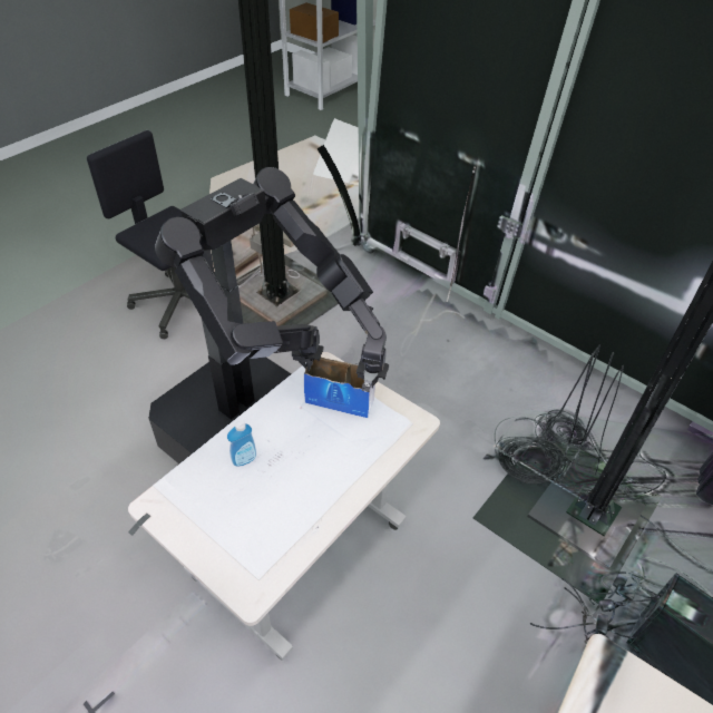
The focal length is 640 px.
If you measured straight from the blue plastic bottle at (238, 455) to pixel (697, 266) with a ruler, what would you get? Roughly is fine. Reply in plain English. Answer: Just about 7 feet.
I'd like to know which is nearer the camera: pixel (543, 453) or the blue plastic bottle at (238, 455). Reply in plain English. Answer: That's the blue plastic bottle at (238, 455).
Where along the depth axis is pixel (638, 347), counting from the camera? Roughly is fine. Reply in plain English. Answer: Estimated at 10 feet.
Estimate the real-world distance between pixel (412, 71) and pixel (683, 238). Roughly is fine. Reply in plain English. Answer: I get 5 feet.
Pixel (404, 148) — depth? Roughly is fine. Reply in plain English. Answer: It's 11 feet away.
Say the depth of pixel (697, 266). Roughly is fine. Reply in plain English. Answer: Roughly 9 feet.
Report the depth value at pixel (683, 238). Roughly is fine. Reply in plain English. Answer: The camera is 9 feet from pixel (683, 238).
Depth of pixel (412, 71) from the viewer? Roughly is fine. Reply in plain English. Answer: Maybe 10 feet.
